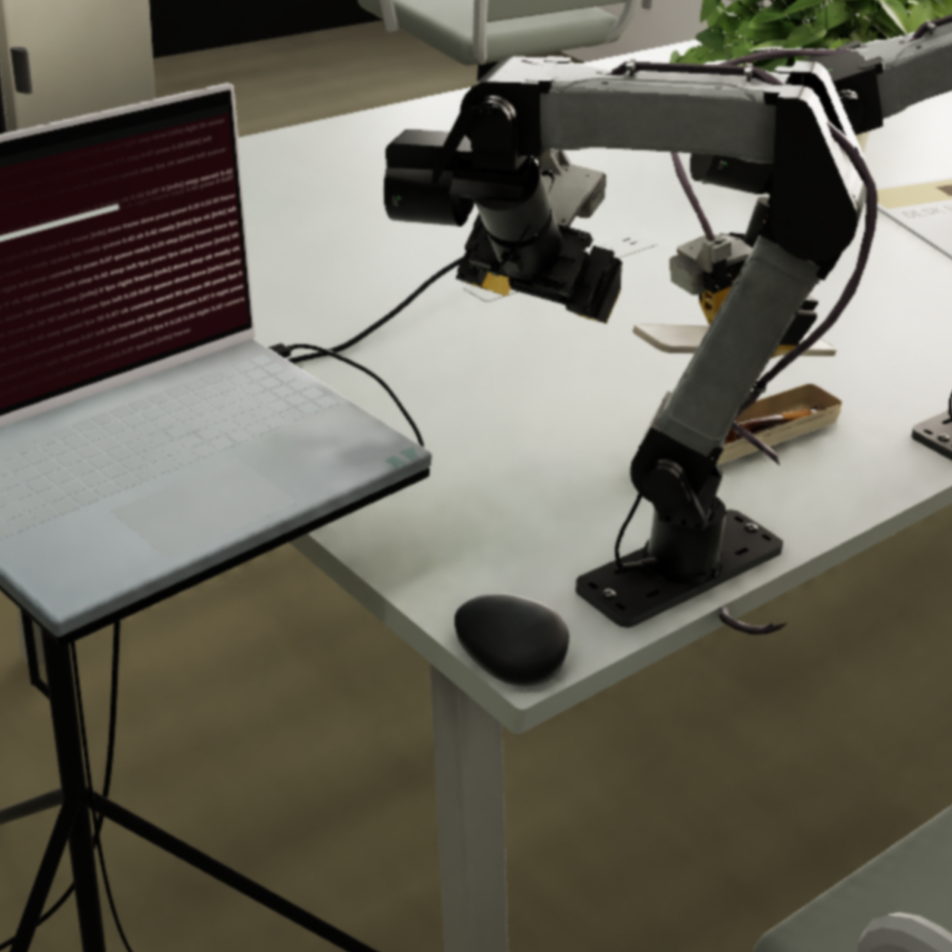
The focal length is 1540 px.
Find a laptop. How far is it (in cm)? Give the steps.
Pixel: (27, 417)
Edge pixels: (3, 134), (203, 570)
Span in pixels = √((203 − 3)² + (570 − 134)²) = 480 px
True span ≈ 38.1 cm
Depth = focal length × true span / span in pixels = 1540 × 38.1 / 480 = 122.2 cm
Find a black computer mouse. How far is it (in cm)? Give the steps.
Pixel: (515, 645)
Edge pixels: (454, 620), (564, 656)
Span in pixels = √((564 − 454)² + (656 − 620)²) = 116 px
True span ≈ 9.8 cm
Depth = focal length × true span / span in pixels = 1540 × 9.8 / 116 = 130.1 cm
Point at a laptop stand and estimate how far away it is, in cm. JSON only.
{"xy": [94, 946], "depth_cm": 177.8}
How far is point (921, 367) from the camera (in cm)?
172.2
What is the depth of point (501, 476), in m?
1.479
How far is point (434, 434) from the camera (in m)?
1.535
